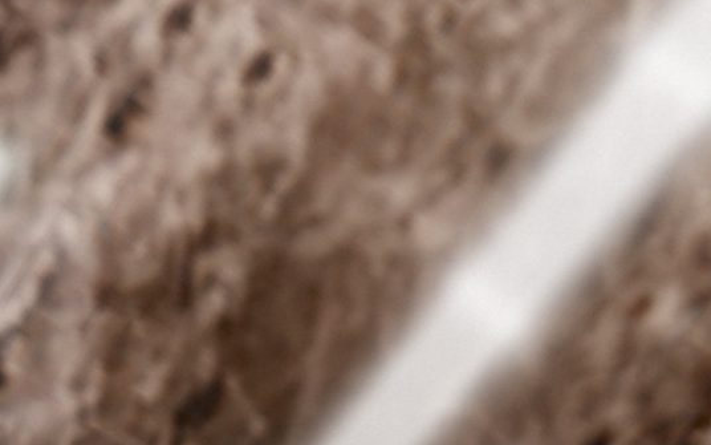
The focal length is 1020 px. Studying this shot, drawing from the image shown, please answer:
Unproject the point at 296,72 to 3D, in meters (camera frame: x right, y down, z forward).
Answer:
(-0.004, -0.011, 0.072)

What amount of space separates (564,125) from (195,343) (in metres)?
0.032

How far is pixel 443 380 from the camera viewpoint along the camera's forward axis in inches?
3.14

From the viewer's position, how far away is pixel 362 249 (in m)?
0.076

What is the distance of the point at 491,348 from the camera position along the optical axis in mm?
79

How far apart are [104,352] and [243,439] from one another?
1.3cm

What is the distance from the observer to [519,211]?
0.075 metres

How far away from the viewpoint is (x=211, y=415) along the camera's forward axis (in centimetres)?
8.0

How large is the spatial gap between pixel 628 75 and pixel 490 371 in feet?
0.081

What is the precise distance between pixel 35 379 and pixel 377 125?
3.3 centimetres

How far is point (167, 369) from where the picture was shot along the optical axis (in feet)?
0.259

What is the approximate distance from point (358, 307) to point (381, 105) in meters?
0.016

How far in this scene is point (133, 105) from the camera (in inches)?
2.85

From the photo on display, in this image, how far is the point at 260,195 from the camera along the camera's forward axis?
75mm

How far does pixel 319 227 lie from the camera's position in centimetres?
7.6

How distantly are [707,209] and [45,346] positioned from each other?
0.167ft

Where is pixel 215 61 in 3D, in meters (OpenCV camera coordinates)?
(-0.010, -0.011, 0.071)

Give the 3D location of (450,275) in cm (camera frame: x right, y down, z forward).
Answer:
(0.7, 0.4, 7.7)
